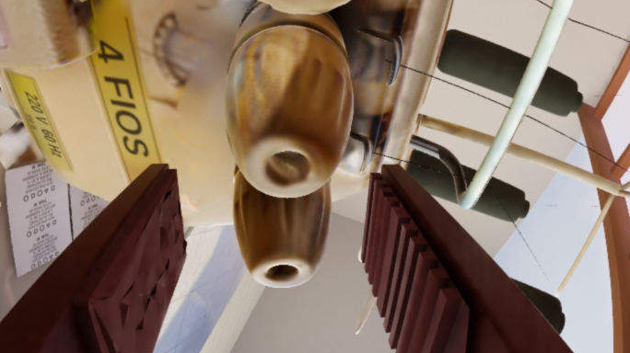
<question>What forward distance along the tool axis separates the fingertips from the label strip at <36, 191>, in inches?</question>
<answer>I'd say 4.9 inches.</answer>
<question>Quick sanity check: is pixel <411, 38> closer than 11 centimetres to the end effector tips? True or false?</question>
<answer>True.</answer>
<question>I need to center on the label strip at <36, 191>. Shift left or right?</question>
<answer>Looks like left.</answer>
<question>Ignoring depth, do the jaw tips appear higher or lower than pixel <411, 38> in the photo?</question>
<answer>The jaw tips are lower in the photo.</answer>
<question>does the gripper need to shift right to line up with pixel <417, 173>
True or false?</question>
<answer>True.</answer>
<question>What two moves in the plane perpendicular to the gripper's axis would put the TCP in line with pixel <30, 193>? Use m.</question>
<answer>Aligning the claw with pixel <30, 193> in gripper coordinates takes 0.155 metres to the left and 0.044 metres down.</answer>
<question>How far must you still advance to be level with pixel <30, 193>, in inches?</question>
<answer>It's 4.8 inches.</answer>
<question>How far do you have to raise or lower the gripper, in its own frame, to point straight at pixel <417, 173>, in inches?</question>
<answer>In gripper coordinates, the vertical correction needed to align with pixel <417, 173> is 4.4 inches down.</answer>
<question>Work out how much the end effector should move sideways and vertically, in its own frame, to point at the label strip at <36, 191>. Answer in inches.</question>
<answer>The gripper should go 6.0 inches to the left and 1.7 inches down.</answer>
